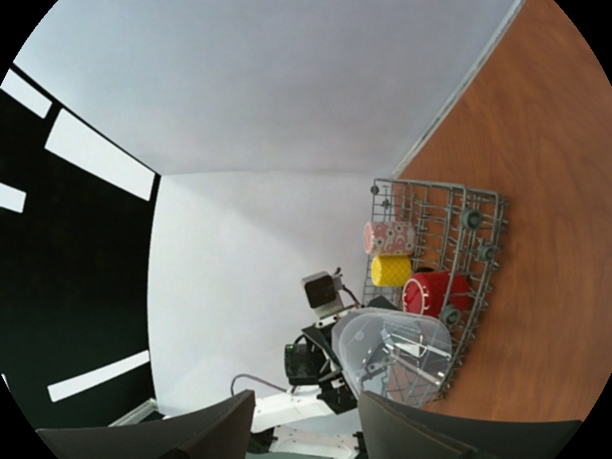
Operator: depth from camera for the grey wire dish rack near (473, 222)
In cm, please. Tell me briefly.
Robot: Approximately 20.2 cm.
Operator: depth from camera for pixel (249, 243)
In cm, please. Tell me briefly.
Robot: Approximately 78.7 cm.
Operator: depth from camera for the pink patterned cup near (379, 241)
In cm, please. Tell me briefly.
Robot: Approximately 52.7 cm.
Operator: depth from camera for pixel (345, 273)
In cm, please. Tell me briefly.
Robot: Approximately 76.1 cm.
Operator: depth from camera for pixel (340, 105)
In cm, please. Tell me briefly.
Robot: Approximately 46.4 cm.
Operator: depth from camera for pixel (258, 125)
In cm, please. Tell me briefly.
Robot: Approximately 55.0 cm.
